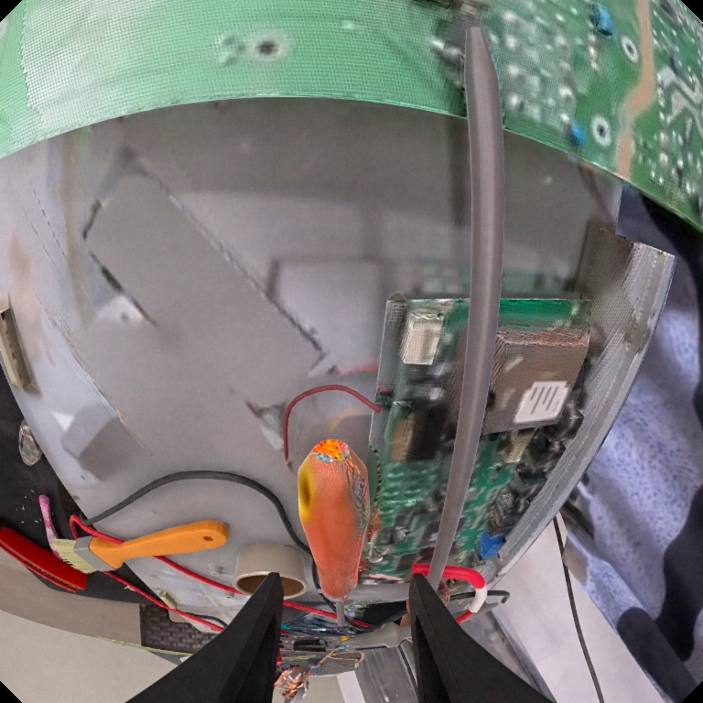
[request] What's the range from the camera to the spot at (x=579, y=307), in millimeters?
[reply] 101 millimeters
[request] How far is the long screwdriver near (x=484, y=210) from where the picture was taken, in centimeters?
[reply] 5.4 centimeters
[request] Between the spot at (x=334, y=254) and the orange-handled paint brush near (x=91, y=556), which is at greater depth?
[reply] the orange-handled paint brush near (x=91, y=556)
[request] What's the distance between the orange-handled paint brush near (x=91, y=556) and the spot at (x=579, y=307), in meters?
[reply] 0.319 meters
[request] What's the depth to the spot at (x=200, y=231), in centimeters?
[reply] 9.0 centimeters
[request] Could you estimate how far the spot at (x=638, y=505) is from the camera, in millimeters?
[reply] 147 millimeters
